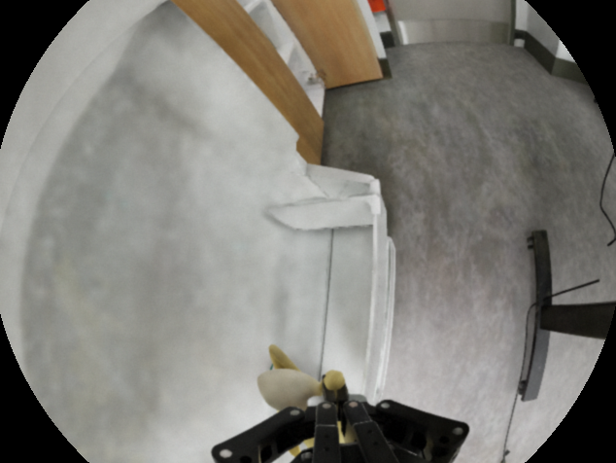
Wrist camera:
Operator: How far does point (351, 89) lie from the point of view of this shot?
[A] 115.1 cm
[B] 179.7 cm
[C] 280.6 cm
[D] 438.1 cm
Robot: A
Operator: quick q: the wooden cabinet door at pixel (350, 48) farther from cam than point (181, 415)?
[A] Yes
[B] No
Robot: A
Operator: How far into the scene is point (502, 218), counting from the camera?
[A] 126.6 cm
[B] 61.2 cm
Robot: B
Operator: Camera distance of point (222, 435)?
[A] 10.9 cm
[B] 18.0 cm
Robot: B
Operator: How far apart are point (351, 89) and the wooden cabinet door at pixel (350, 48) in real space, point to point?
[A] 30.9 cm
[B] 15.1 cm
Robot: A
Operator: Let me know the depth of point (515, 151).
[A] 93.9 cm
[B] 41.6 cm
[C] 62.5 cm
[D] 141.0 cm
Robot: C
